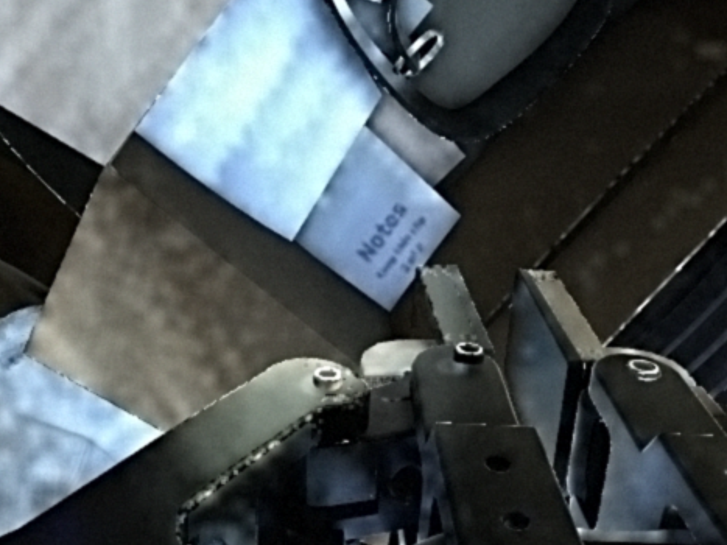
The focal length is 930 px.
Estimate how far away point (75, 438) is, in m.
0.638
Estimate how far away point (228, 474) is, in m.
0.101
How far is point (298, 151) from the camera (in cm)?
56.2
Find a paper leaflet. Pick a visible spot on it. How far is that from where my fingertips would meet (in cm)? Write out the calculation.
Where the fingertips would meet: pixel (479, 323), depth ~ 17.1 cm
Paper leaflet: pixel (394, 204), depth ~ 57.9 cm
Ahead = object depth - fingertip depth = 57.9 - 17.1 = 40.8 cm
Right of the fingertips ~ 4.0 cm
Down from the fingertips ~ -4.6 cm
Distance = sqrt(ahead**2 + right**2 + down**2) = sqrt(40.8**2 + 4.0**2 + (-4.6)**2) = 41.3 cm
